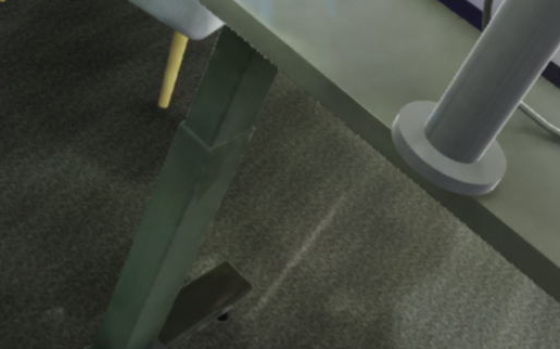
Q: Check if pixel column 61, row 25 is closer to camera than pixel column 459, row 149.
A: No
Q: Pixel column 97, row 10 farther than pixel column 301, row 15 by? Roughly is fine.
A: Approximately 1.5 metres
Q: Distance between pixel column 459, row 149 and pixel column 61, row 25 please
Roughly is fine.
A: Approximately 1.6 metres
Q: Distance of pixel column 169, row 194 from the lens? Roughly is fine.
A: Approximately 1.0 metres
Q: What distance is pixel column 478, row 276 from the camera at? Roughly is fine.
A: Approximately 1.8 metres
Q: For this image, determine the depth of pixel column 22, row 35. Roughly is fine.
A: Approximately 1.8 metres
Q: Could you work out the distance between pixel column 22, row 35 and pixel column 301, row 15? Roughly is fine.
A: Approximately 1.5 metres
